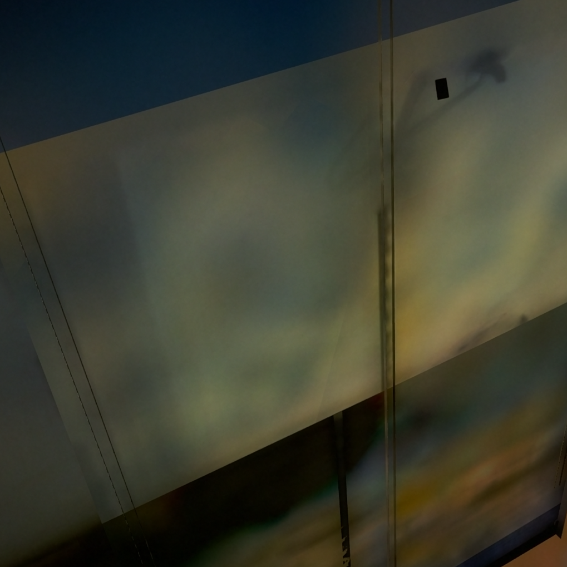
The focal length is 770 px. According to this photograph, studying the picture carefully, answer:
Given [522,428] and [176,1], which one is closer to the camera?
[176,1]

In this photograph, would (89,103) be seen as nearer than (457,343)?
Yes

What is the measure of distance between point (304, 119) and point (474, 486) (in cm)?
128.7

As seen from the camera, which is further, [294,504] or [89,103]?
[294,504]

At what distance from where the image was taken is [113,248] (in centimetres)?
115.8

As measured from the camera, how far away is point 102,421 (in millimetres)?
1324

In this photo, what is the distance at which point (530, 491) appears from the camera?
2.272 meters

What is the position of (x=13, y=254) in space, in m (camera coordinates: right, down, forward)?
(-0.380, -0.041, 1.085)

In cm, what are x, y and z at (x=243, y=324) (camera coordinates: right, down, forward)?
(-7.1, 7.2, 136.5)

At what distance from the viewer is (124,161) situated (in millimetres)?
1093

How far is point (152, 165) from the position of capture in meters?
1.118

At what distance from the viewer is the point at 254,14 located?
3.519ft

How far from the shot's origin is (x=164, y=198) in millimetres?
1156

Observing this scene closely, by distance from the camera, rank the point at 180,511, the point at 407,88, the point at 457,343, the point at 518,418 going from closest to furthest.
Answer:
1. the point at 407,88
2. the point at 180,511
3. the point at 457,343
4. the point at 518,418

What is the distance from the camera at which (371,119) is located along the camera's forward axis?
49.86 inches

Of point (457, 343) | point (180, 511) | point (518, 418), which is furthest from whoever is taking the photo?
point (518, 418)

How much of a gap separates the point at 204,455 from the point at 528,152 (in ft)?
2.826

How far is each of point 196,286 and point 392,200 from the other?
38.8cm

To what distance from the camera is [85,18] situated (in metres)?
0.966

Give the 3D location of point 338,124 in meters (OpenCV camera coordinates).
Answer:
(0.089, -0.255, 1.240)

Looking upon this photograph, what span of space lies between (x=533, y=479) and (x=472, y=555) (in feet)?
0.973

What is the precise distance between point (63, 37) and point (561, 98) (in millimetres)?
947

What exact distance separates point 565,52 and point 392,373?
71.6 centimetres
